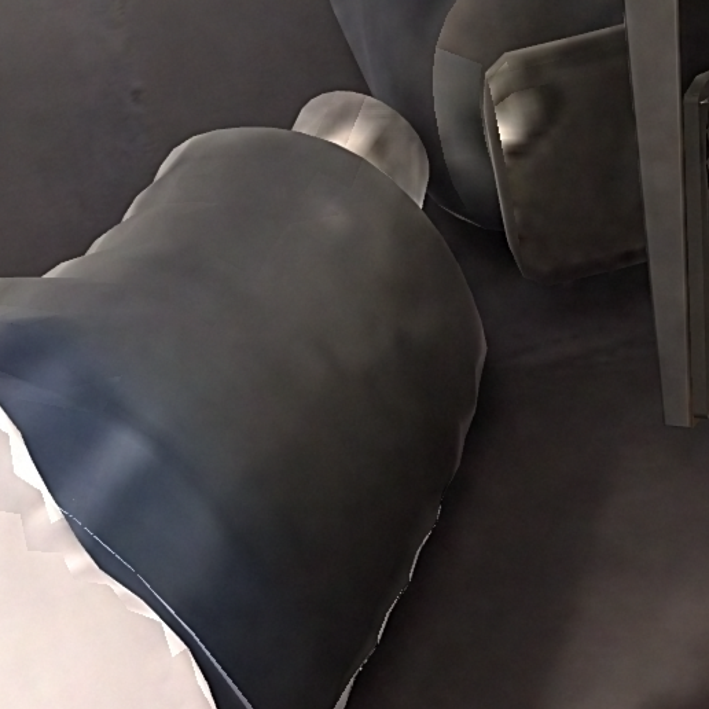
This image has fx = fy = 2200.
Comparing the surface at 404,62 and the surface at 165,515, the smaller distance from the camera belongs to the surface at 165,515.
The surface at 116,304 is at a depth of 29.7 cm.
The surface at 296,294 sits 31.2 cm from the camera.
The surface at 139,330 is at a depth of 29.4 cm.
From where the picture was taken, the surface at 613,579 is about 31.4 cm away.
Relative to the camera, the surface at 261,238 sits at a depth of 31.5 cm.
